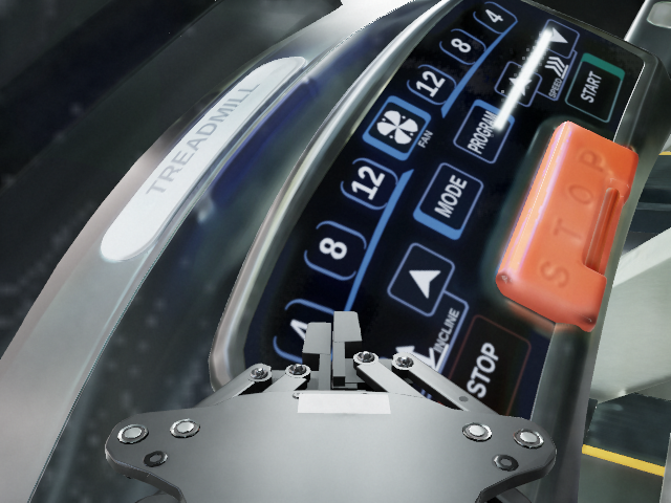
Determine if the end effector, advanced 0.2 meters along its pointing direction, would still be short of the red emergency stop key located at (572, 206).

No.

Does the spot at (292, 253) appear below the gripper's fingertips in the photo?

No.

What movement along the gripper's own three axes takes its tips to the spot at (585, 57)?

Looks like 0.150 meters to the right, 0.078 meters up and 0.199 meters forward.

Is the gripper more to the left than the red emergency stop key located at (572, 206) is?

Yes.

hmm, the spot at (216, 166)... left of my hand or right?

Left, no doubt.

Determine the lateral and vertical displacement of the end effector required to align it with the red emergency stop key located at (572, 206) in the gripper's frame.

To line the gripper up with the red emergency stop key located at (572, 206) in its own frame, it should move 0.112 meters to the right and 0.014 meters up.

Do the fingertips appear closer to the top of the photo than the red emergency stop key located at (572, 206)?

No.

